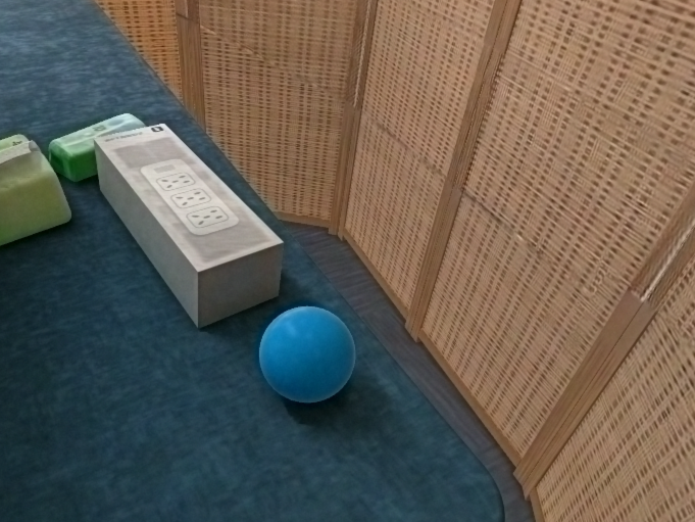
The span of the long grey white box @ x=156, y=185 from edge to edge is 10.0 cm.
